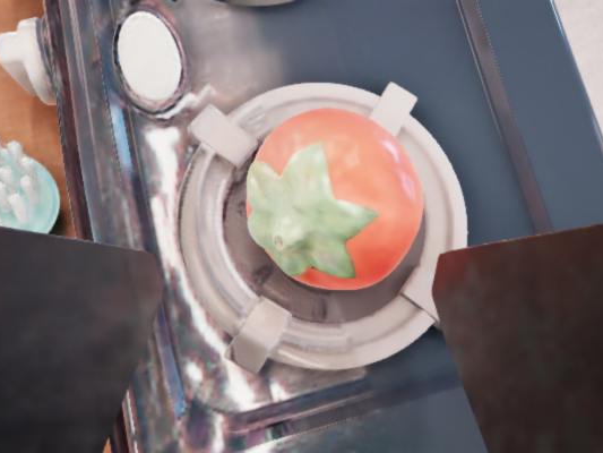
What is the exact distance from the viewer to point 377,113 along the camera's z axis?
0.472ft

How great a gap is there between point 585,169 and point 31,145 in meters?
0.183

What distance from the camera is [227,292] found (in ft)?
0.427

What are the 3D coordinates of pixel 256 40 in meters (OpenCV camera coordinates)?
(-0.014, -0.056, 0.152)

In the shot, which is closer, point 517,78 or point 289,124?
point 289,124

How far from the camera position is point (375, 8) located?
0.525ft

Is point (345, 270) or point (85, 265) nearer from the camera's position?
point (85, 265)

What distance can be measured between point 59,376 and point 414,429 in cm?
9.3

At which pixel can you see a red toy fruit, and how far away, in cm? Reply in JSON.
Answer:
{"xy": [308, 198], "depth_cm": 9.9}

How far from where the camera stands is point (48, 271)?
6.5 cm

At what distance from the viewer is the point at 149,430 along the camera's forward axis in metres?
0.122

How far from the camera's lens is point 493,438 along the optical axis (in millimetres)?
81

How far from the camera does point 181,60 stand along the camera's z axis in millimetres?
143

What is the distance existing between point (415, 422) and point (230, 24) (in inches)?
4.92

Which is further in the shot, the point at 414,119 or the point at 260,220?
the point at 414,119

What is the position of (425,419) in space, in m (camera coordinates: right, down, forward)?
(0.032, 0.050, 0.131)

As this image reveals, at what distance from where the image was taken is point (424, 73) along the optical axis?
0.517ft

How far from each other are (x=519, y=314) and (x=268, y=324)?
2.74 inches
